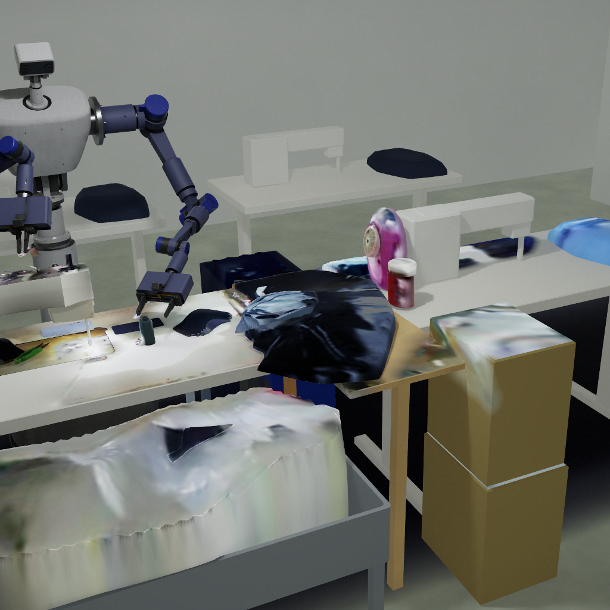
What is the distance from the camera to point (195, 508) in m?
1.753

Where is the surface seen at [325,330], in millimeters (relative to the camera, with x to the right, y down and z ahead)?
(59, 74, 2322)

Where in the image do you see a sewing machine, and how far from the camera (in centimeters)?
(64, 298), 226.8 centimeters

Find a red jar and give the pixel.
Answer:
(401, 285)

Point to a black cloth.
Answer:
(352,351)

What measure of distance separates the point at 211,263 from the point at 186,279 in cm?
109.0

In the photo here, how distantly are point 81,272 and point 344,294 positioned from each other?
2.633 ft

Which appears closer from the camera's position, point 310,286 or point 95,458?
point 95,458

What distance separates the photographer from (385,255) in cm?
263.6

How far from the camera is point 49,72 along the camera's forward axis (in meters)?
2.560

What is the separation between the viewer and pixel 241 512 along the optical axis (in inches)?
71.20

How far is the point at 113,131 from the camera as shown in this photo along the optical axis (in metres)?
2.830

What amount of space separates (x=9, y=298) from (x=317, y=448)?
0.943 meters

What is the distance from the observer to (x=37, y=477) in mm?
1858

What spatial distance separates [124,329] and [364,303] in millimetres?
736

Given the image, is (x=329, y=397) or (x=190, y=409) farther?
(x=329, y=397)

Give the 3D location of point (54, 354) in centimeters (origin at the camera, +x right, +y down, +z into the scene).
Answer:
(-71.9, 14.1, 233.2)

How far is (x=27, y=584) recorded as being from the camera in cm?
162.4

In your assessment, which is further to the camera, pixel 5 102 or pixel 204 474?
pixel 5 102

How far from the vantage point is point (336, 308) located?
2.440 metres
